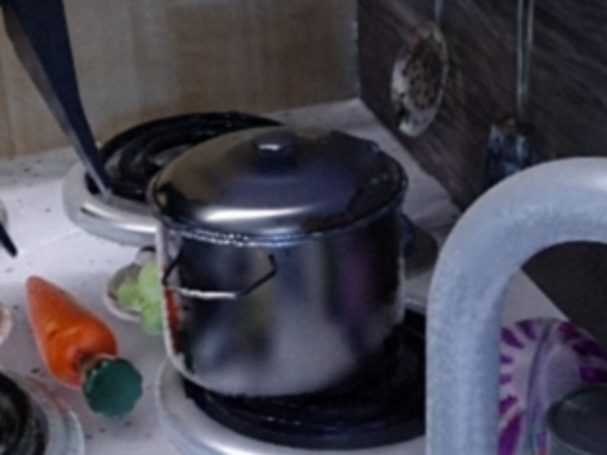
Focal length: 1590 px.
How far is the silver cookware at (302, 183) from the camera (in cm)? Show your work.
Real size ≈ 8.8 cm
Edges: (154, 183), (404, 183)
Size in pixels = 404 - 154 = 250 px
Depth = focal length · real size / size in pixels = 1590 · 8.8 / 250 = 56.0 cm
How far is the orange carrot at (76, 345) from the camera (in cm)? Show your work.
Real size ≈ 2.9 cm
Edges: (50, 372), (102, 321)
Size in pixels = √((102 - 50)² + (372 - 321)²) = 73 px
Depth = focal length · real size / size in pixels = 1590 · 2.9 / 73 = 63.2 cm
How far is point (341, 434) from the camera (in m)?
0.553
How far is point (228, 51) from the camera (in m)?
0.832
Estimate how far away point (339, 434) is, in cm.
55.3
